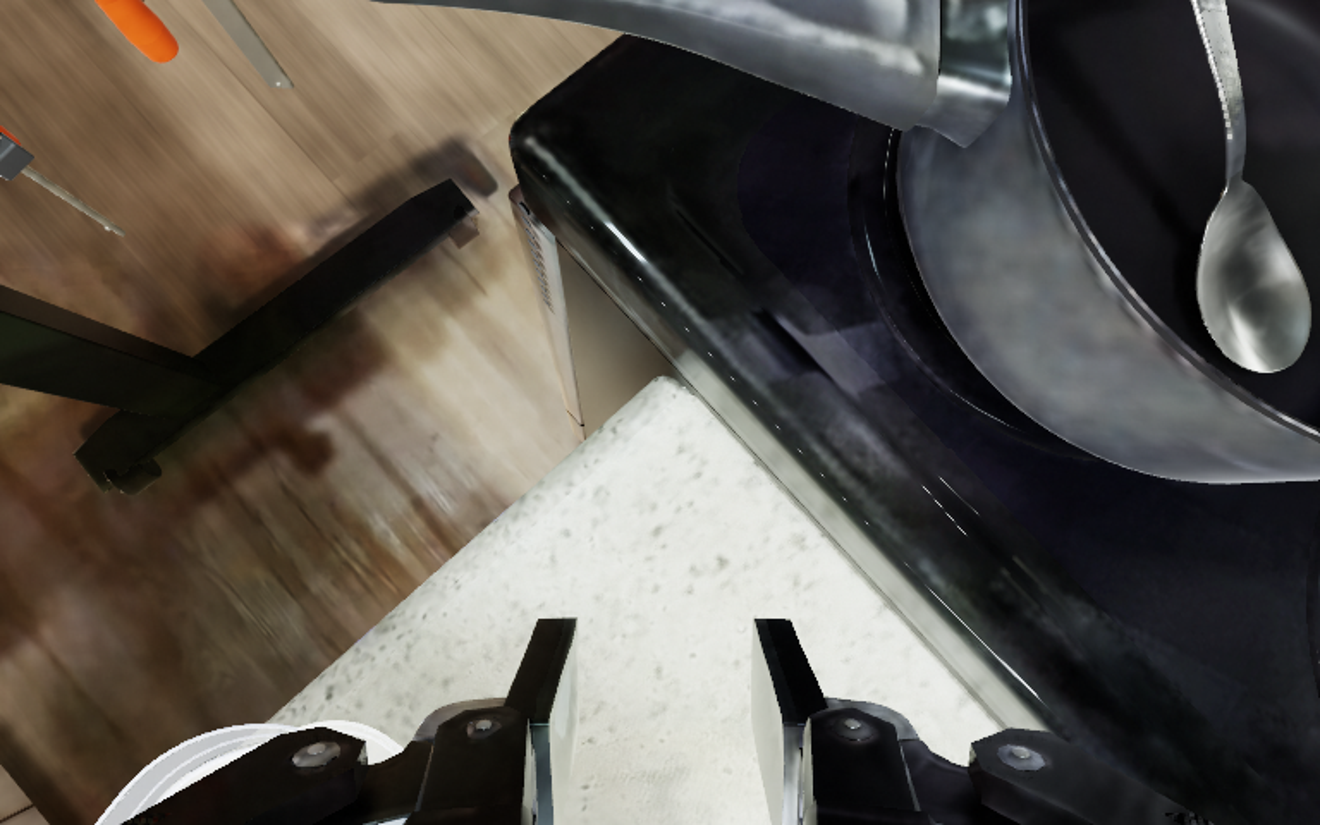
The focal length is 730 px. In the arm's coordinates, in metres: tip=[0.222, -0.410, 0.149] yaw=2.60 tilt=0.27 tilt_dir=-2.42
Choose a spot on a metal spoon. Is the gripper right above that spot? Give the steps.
Metal spoon: pixel (1243, 234)
Going straight down, the gripper lands at: (631, 595)
Error right in the image ≈ 0.197 m
Error up in the image ≈ 0.119 m
Image right, in the arm's axes = (cos(yaw), sin(yaw)) = (cos(2.60), sin(2.60)) = (-0.857, 0.516)
Image up, in the arm's axes = (-sin(yaw), cos(yaw)) = (-0.516, -0.857)
Move = error right * image right + error up * image up = 0.197 * (-0.857, 0.516) + 0.119 * (-0.516, -0.857) = (-0.230, 0.000) m
Target = tip + move = (0.222, -0.410) + (-0.230, 0.000) = (-0.008, -0.410) m
Length of the move = sqrt((-0.230)^2 + 0.000^2) = 0.230 m
Lined up (within 0.02 m)? 0.230 >= 0.02, so no
